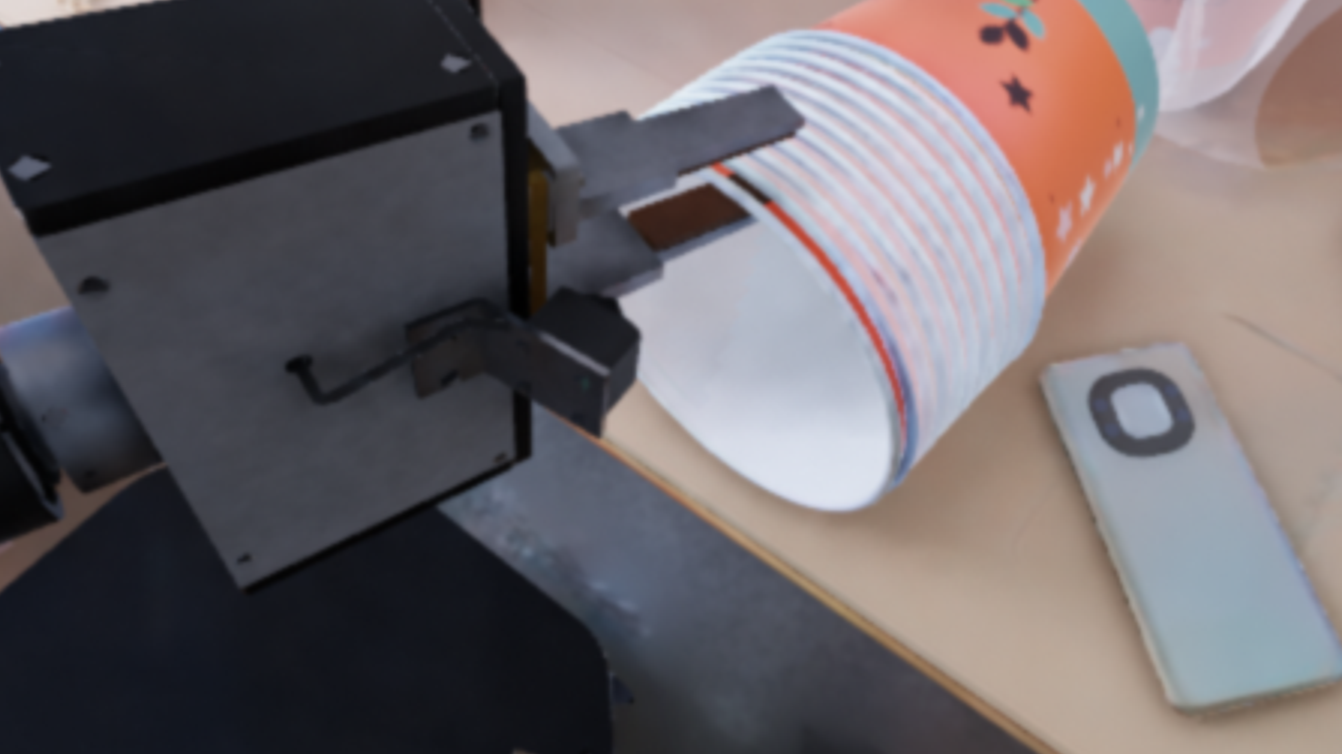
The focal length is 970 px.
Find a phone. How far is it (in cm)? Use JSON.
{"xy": [1250, 584], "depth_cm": 39.4}
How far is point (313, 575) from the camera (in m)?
0.757
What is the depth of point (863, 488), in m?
0.372
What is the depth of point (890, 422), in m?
0.314
